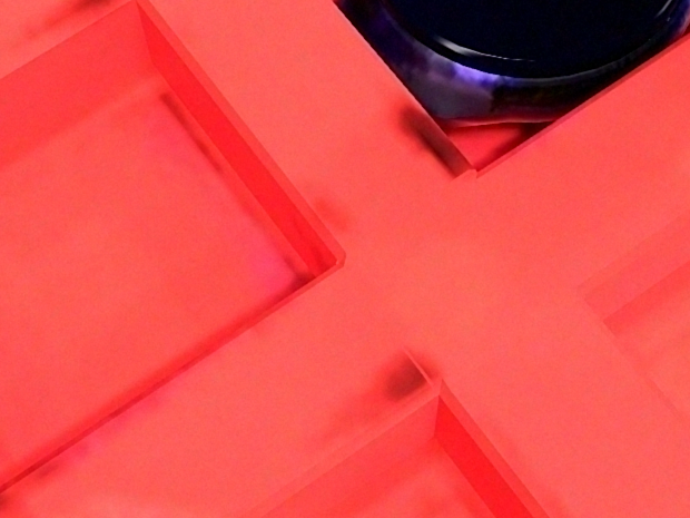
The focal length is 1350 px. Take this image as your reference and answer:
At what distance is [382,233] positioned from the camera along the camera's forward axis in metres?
0.170

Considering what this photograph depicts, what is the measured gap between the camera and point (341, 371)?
16.3 centimetres

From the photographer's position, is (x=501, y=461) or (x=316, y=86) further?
(x=316, y=86)

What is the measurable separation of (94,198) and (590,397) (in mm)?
76

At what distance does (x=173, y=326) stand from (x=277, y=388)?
27mm

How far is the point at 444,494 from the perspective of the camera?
0.173 metres

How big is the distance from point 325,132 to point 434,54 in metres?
0.019

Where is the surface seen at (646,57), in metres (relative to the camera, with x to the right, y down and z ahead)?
(0.040, -0.027, 0.182)

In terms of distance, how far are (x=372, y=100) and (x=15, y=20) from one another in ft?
0.166

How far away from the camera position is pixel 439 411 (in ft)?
0.547

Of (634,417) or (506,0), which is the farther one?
(506,0)

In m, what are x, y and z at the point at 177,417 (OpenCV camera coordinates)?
(-0.020, 0.019, 0.161)

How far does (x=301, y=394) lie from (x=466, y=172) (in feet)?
0.119

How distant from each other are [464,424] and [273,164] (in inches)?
1.66

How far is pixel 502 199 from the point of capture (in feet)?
0.563

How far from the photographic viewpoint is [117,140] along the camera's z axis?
19.6cm

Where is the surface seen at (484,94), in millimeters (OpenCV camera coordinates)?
(19, -22, 182)

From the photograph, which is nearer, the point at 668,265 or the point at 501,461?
the point at 501,461

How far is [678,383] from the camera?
0.178 metres

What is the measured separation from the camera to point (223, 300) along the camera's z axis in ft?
0.607

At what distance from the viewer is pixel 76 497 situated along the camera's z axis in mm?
157
